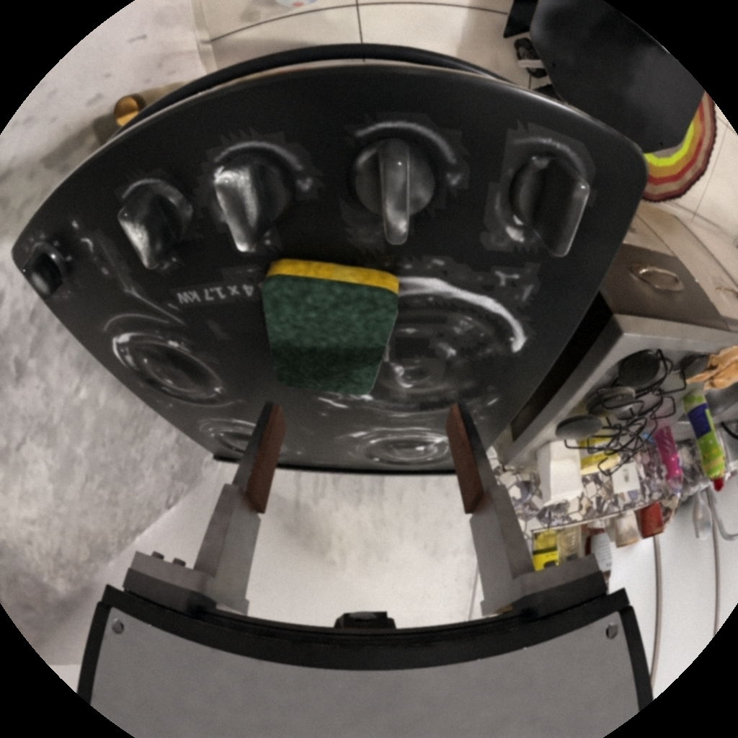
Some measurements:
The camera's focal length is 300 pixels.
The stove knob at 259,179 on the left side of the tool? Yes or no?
yes
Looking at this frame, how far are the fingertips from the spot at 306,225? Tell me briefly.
roughly 10.0 centimetres
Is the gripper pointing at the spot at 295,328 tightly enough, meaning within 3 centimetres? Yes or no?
no
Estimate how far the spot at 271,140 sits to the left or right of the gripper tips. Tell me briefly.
Best guess: 4.1 centimetres to the left.
